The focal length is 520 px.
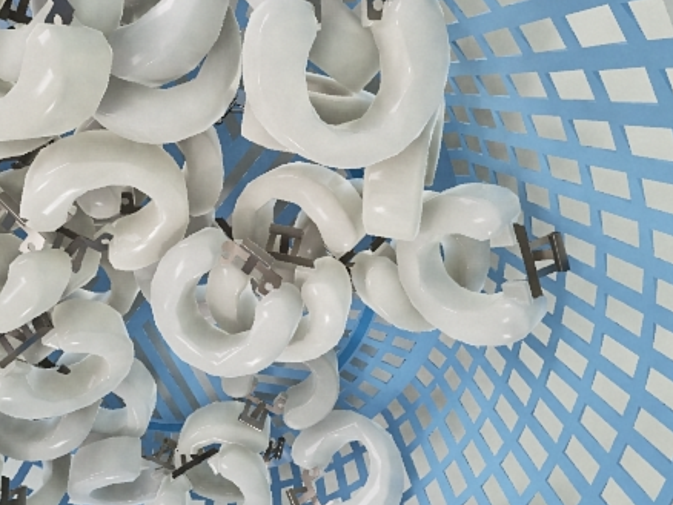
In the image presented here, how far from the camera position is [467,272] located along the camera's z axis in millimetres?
160

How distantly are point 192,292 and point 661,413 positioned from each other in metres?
0.115

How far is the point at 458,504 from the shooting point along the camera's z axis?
0.564 feet

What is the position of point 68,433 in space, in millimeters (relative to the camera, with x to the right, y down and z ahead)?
(-91, 62, 174)

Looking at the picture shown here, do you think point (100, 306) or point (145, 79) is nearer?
point (145, 79)

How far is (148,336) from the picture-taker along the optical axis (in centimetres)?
18.8

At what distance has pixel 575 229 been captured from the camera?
0.123m

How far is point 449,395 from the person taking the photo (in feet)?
0.615

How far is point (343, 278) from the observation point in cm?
14.5

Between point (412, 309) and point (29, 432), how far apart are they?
0.456 ft

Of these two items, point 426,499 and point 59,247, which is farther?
point 426,499

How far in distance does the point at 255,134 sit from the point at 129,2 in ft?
0.139

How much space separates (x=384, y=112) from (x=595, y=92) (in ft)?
0.126

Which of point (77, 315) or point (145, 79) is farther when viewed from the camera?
point (77, 315)

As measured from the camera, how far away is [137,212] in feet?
0.472

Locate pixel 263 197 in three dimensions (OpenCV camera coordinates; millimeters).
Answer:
(-21, -16, 146)

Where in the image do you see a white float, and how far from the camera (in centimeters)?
(306, 407), 18.8 centimeters

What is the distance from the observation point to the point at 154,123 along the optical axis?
11.0 centimetres
